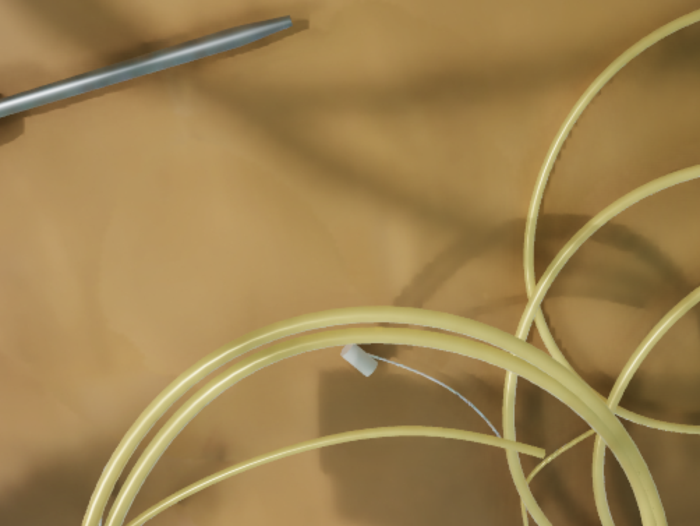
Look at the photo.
Let me know the depth of the yellow string coils @ x=596, y=222. Report lengths in millimetres.
Answer: 113 mm
Camera-to-spot at x=4, y=99 range, in millimetres?
Answer: 102 mm
Camera distance of the spot at x=165, y=401, in millimetres?
Answer: 67 mm
If I'm looking through this camera, how far away is the spot at x=526, y=345, in millimetres?
Answer: 67 mm
closer to camera: the spot at x=653, y=35 or the spot at x=531, y=508?
Answer: the spot at x=653, y=35
